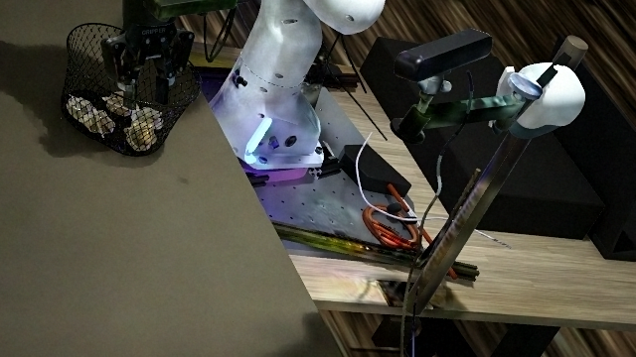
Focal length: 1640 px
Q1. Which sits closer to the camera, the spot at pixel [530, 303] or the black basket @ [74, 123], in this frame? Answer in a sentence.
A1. The black basket @ [74, 123] is closer.

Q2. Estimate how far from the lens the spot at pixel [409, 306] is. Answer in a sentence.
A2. The spot at pixel [409, 306] sits about 262 centimeters away.

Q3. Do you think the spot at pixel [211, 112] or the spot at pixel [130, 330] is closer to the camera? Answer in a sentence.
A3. The spot at pixel [130, 330] is nearer the lens.

